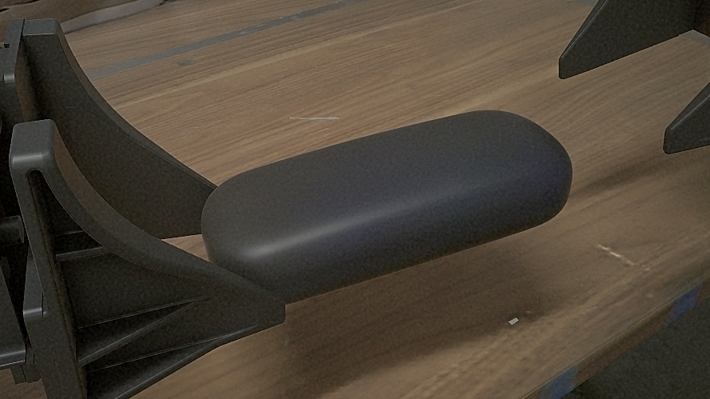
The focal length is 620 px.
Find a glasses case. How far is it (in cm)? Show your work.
Position in the image: (293, 223)
Endpoints: (207, 255), (564, 148)
Size in the image = √((564 - 207)² + (255 - 148)²) = 373 px
Actual size ≈ 15.5 cm
Depth = focal length × actual size / size in the image = 620 × 15.5 / 373 = 25.8 cm
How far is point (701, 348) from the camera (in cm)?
97.0
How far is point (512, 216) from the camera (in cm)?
25.6
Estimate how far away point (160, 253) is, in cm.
19.9
